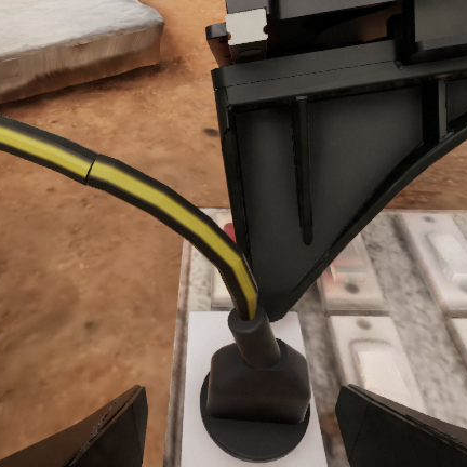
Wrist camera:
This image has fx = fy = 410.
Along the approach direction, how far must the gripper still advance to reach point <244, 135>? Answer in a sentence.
Along the tool axis, point <244, 135> sits beyond the tool tip by 5.5 cm.
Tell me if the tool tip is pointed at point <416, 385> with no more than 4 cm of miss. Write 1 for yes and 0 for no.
0
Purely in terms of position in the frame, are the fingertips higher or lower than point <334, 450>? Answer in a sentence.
The fingertips are higher in the frame.
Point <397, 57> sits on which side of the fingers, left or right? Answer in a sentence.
Compared with the jaws, point <397, 57> is off to the right.
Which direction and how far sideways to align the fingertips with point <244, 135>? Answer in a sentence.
The horizontal offset in the image from the tool tip to point <244, 135> is 0.2 cm right.
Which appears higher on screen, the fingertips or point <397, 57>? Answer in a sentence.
In the photo, point <397, 57> appears higher than the fingertips.
